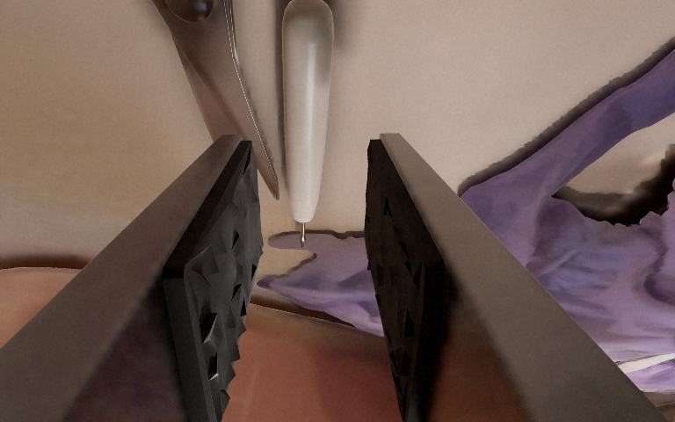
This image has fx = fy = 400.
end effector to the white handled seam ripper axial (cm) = 1.2
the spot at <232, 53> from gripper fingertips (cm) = 3.5
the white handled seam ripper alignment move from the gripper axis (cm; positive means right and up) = -0.1, 2.7
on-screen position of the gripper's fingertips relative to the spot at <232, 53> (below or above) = below
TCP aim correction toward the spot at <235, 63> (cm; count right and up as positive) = -1.6, 2.3
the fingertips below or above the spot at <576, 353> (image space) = above
